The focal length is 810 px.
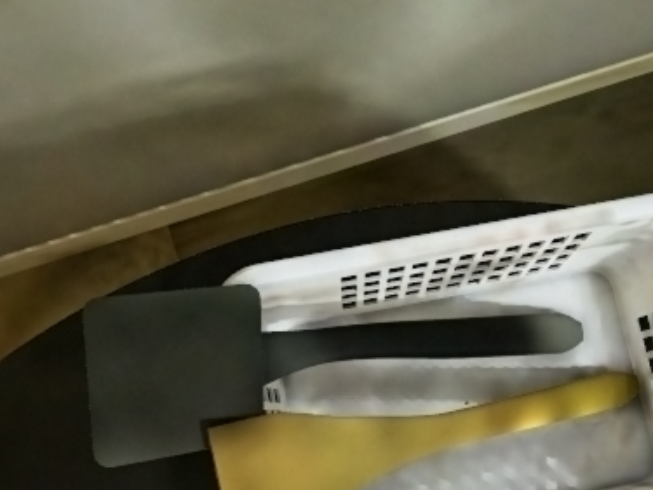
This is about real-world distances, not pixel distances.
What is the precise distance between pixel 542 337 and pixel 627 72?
0.993 meters

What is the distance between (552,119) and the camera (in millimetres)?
1397

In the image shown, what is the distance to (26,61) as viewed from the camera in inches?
31.34

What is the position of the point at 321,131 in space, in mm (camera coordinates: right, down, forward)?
(-6, -165, 1201)

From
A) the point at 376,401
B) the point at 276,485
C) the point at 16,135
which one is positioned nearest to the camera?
the point at 276,485

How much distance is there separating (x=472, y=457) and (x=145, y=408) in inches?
8.93

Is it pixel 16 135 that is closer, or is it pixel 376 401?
pixel 376 401

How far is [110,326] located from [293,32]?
0.546 meters

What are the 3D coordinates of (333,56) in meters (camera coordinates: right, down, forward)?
(0.010, -0.225, 0.982)

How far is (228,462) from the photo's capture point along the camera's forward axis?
41.0 centimetres

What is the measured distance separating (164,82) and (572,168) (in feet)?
2.484

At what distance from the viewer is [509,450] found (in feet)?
1.746

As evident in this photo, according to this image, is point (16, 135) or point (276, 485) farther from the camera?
point (16, 135)

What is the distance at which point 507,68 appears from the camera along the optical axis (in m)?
1.197

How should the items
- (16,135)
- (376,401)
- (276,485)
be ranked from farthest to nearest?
(16,135) → (376,401) → (276,485)

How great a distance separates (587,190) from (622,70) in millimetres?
211

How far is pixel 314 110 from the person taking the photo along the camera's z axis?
1119 millimetres

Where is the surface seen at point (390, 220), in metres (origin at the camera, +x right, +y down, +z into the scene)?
(0.046, -0.017, 0.574)

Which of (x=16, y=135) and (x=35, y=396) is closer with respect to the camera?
(x=35, y=396)

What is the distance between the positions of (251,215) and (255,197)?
31 millimetres

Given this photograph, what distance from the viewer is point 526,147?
138.6 cm

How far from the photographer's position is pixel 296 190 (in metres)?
1.374

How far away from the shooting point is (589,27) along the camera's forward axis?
1144mm
